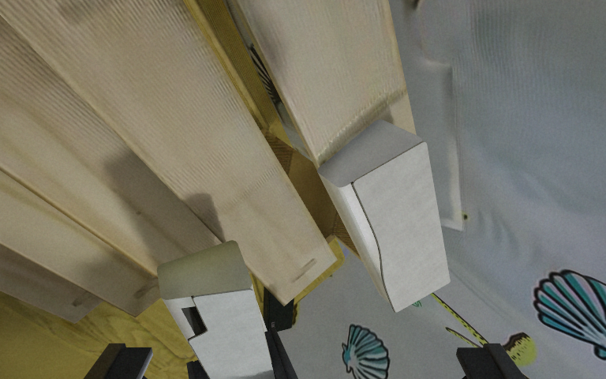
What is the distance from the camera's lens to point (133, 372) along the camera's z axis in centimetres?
8.9

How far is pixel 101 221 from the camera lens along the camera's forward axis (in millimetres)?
265

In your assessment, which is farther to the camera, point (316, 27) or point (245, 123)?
point (245, 123)

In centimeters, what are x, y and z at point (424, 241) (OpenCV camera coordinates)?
(8.0, 3.4, 23.6)

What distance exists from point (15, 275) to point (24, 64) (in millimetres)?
267

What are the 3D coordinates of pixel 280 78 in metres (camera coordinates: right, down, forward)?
(-0.010, -0.049, 0.158)

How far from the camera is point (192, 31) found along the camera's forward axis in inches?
7.25

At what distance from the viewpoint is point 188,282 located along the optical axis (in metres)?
0.197

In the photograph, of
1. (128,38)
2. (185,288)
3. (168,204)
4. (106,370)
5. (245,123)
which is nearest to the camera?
(106,370)

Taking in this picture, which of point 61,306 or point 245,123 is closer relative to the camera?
point 245,123

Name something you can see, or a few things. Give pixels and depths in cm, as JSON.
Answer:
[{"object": "white flat case", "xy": [201, 309], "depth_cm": 19.8}, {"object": "white rectangular box", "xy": [385, 220], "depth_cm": 20.8}]

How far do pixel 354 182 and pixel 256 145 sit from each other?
3.37 inches

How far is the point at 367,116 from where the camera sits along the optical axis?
7.83 inches

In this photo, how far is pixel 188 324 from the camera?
0.210m

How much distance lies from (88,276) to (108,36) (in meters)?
0.265

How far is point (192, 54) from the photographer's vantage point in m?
0.189

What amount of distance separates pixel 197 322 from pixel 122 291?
173 mm

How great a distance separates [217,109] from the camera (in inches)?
8.31
